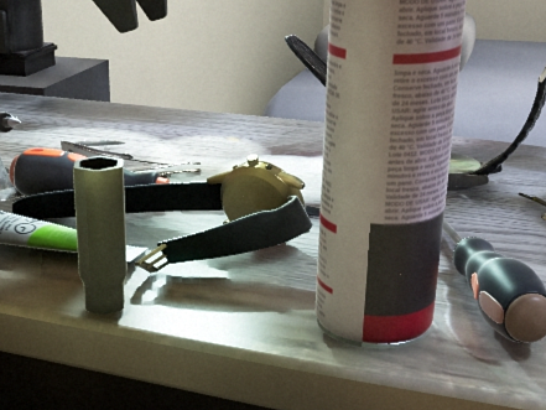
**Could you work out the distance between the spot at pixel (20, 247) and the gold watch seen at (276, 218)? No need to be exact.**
14 centimeters

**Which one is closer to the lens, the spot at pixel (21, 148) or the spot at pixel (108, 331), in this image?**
the spot at pixel (108, 331)

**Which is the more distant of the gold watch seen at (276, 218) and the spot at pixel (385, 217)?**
the gold watch seen at (276, 218)

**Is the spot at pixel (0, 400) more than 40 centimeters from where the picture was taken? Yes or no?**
yes

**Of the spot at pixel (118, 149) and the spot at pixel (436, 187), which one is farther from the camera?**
the spot at pixel (118, 149)

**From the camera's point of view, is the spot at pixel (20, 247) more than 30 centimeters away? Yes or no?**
yes

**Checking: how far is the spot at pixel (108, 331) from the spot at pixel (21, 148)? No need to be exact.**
30 centimeters

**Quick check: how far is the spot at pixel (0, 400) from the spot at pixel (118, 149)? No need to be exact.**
24 centimeters

